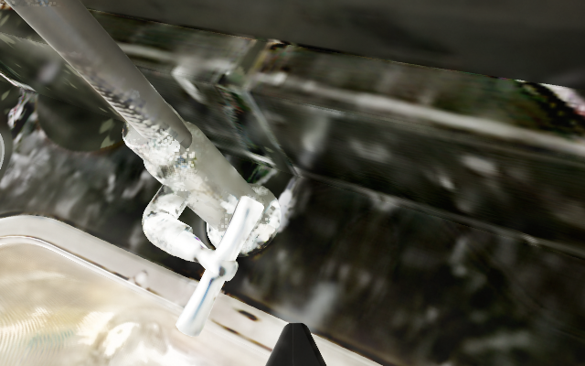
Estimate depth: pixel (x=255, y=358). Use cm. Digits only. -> 41.1
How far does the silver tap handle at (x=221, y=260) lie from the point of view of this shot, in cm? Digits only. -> 18.7
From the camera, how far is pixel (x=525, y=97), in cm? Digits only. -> 16.7
